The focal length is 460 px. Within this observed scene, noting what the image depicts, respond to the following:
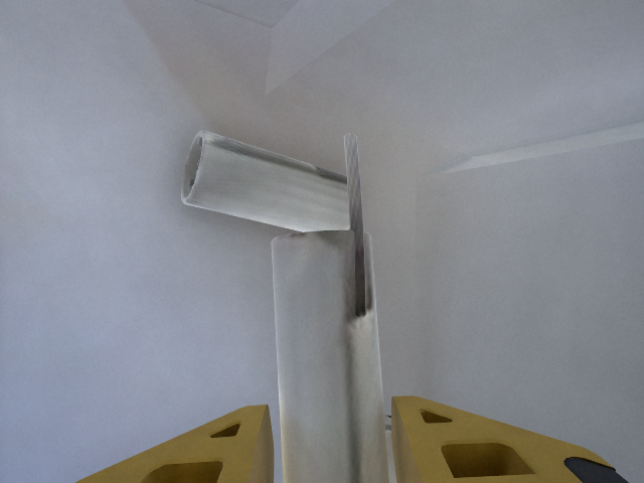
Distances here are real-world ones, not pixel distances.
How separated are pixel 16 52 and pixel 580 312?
0.518 feet

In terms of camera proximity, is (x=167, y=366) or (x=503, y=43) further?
(x=167, y=366)

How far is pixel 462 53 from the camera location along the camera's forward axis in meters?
0.105

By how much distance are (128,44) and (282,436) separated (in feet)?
0.356

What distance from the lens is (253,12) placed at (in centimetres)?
13.7

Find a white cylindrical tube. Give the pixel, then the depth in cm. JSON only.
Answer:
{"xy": [312, 327], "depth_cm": 8.2}

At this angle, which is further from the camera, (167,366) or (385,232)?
(385,232)

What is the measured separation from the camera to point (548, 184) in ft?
0.421

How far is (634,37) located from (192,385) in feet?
0.448

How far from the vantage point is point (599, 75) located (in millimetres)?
110

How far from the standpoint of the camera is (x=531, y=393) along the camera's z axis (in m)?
0.131

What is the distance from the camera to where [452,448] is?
6.9 cm

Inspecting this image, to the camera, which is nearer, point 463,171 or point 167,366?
point 167,366

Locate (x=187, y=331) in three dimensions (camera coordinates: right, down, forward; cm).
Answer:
(-3.9, 2.6, 13.1)

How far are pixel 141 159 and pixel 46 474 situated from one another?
0.084m

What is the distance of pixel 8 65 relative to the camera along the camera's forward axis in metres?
0.111

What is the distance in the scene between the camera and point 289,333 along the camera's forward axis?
3.31 inches

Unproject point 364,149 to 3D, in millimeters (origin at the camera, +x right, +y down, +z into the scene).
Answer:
(15, -33, 162)
